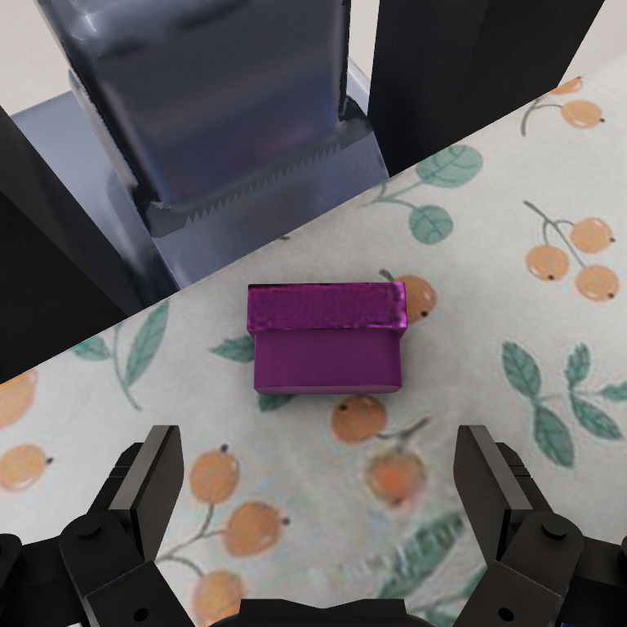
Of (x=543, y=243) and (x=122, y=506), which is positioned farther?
(x=543, y=243)

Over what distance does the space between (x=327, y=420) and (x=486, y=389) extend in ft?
0.230

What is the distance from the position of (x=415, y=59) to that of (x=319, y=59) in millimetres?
145

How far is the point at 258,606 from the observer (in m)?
0.090

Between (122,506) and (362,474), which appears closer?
(122,506)

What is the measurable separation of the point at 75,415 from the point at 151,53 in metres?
0.225

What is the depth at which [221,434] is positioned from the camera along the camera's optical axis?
205 millimetres

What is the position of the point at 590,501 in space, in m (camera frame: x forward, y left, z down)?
(0.191, -0.110, 0.074)

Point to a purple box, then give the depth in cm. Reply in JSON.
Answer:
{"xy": [340, 360], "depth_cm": 18.8}

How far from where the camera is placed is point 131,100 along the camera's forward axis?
0.318m

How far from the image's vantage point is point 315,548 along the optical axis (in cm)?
18.8

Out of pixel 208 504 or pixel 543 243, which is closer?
pixel 208 504

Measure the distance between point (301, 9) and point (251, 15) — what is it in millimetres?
38

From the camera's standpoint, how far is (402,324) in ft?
0.622

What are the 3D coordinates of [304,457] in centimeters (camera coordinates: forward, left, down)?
(20.0, 0.4, 6.0)

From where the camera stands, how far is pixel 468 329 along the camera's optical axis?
8.66 inches

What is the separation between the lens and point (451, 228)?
0.790ft

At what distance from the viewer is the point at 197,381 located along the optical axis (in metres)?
0.214
